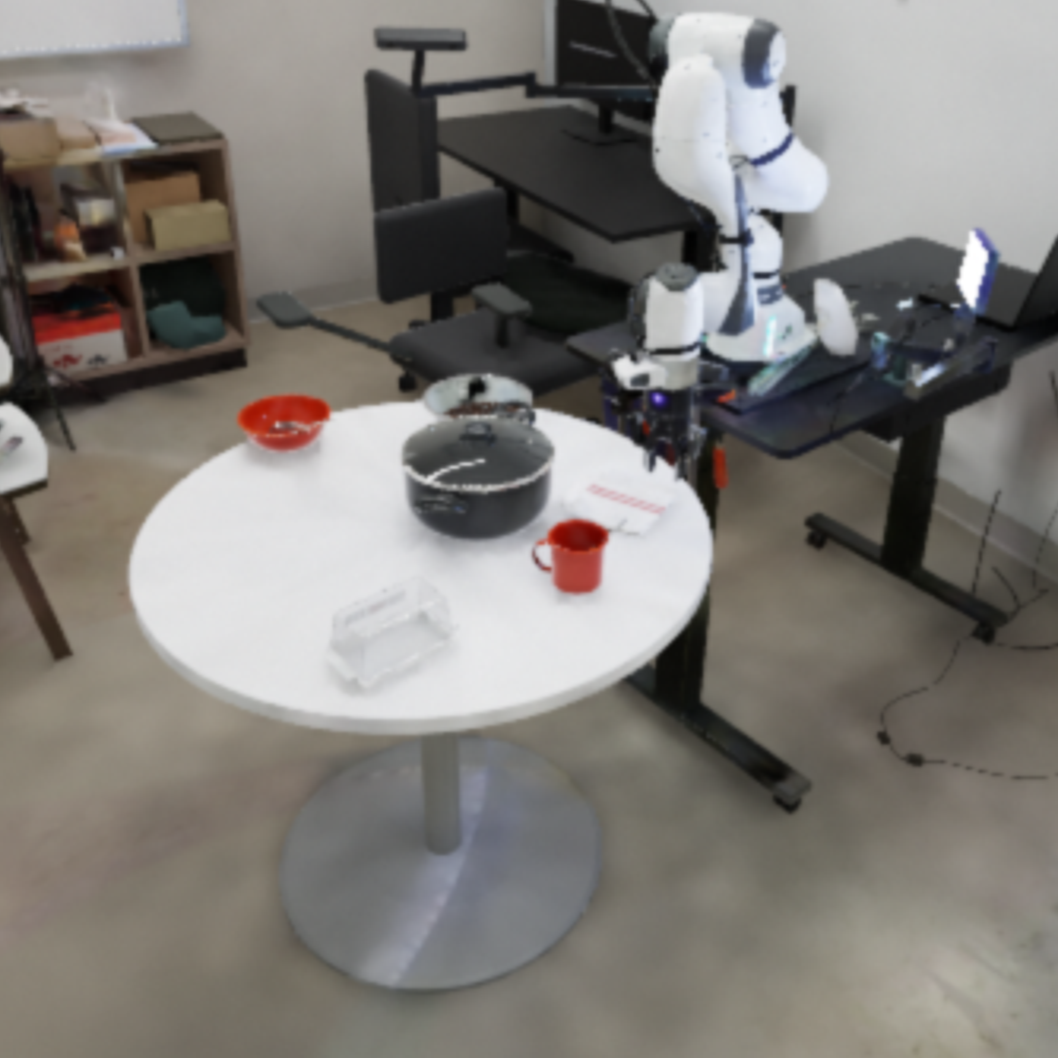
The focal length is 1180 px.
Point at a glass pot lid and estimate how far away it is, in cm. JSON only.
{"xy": [508, 457], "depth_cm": 187.2}
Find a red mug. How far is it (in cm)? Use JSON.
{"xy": [574, 571], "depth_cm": 174.0}
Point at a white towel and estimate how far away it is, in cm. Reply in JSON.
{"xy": [597, 498], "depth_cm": 199.2}
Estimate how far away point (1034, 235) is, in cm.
294.5
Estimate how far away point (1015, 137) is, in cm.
292.9
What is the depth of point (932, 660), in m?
2.804
